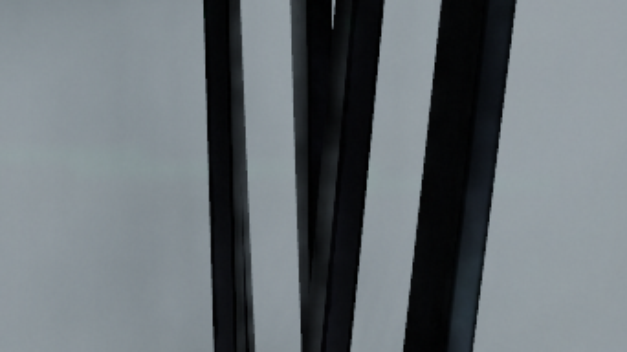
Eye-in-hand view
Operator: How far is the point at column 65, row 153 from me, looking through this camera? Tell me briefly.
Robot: Depth: 14.9 inches.
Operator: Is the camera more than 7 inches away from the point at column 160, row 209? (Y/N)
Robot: Y
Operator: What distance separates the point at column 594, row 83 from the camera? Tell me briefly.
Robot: 14.9 inches, roughly.
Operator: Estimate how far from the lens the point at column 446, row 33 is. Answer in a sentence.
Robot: Its depth is about 5.6 inches.
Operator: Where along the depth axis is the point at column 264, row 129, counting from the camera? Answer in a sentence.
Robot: The depth is 14.9 inches.
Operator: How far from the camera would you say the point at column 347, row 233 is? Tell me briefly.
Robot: Close to 5.1 inches.
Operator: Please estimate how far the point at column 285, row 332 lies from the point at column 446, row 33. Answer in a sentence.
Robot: It comes to 10.5 inches.
